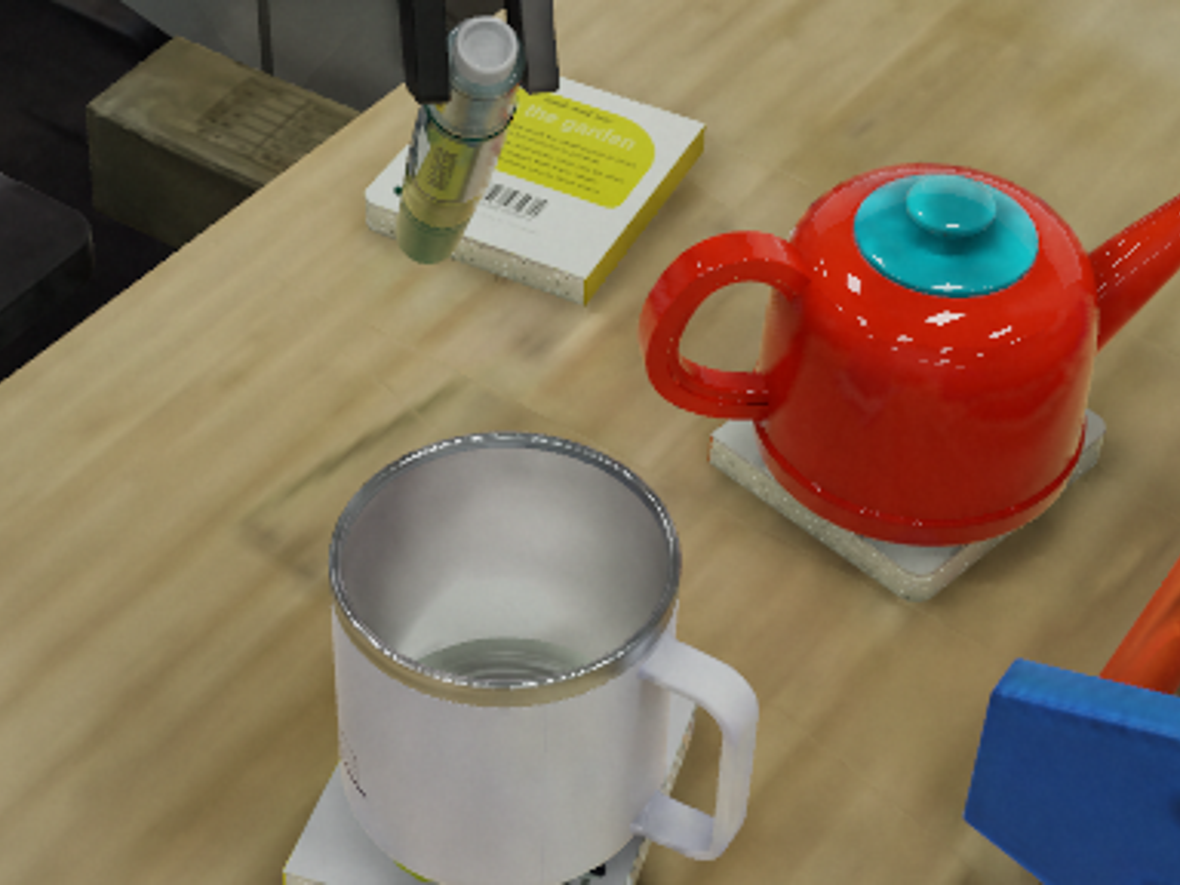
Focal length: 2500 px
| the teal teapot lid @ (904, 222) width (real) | 5.6 cm |
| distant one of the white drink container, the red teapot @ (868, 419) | The red teapot |
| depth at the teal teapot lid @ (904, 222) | 75.6 cm |
